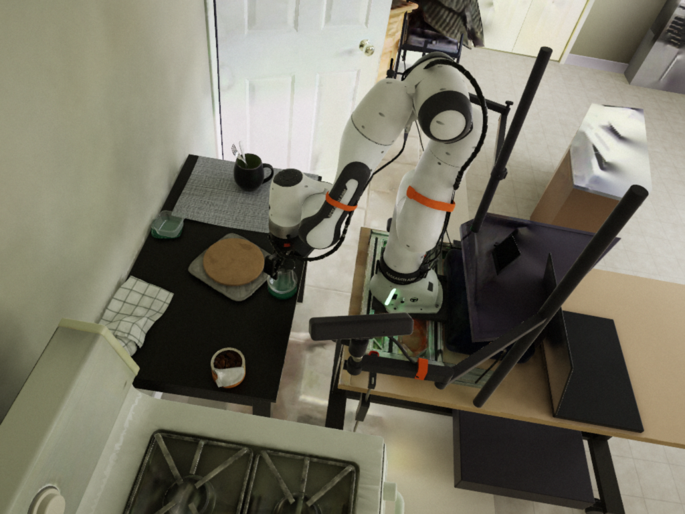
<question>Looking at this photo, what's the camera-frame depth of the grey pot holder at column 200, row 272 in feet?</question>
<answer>5.0 ft or so.</answer>
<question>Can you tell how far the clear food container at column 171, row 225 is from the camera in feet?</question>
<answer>That's 5.3 ft.</answer>
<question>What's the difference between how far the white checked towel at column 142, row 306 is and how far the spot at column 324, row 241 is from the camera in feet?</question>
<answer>Estimated 0.7 ft.</answer>
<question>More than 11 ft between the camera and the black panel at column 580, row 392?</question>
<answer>no</answer>
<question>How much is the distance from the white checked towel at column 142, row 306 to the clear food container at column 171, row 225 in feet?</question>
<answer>1.1 ft</answer>
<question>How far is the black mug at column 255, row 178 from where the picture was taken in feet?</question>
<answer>It's about 5.6 ft away.</answer>
